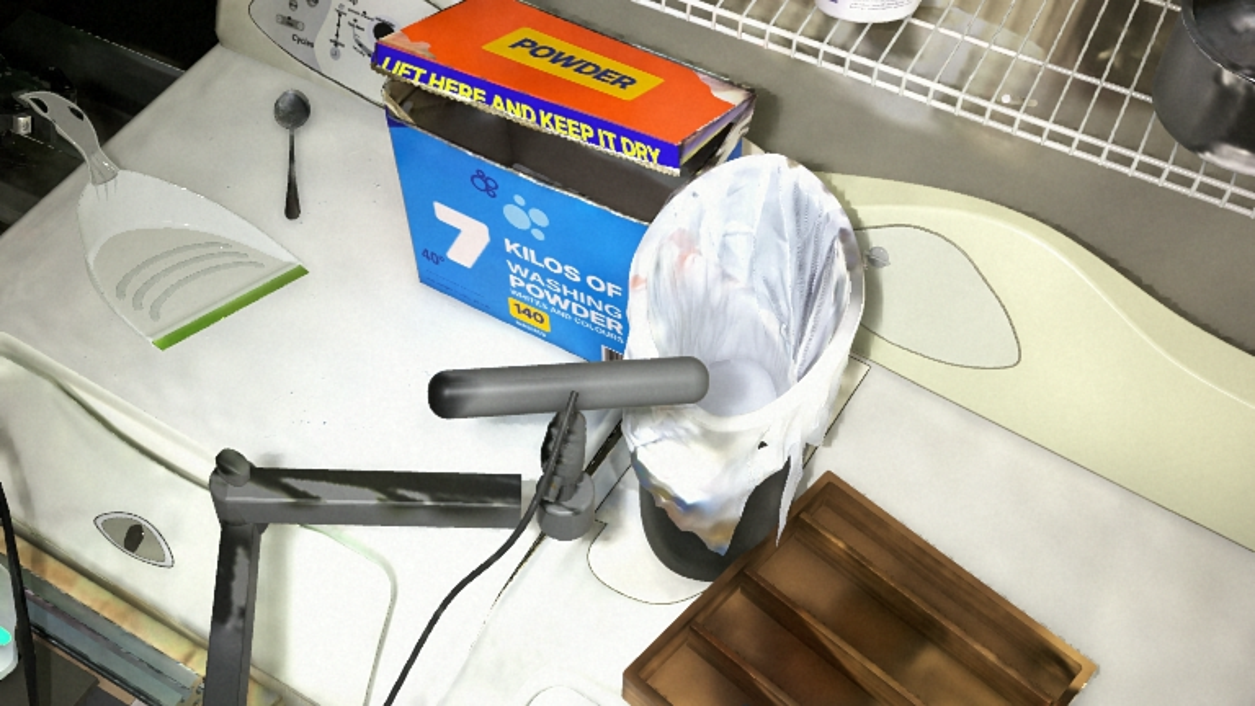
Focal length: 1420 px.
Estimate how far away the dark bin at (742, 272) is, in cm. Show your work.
Actual size ≈ 37.1 cm
Edges: (664, 565), (786, 157)
Size in pixels = √((786 - 664)² + (565 - 157)²) = 426 px
Distance = focal length · actual size / size in pixels = 1420 · 37.1 / 426 = 123.7 cm
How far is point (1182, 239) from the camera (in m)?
1.667
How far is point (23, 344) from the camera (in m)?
1.424
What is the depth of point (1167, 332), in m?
1.291
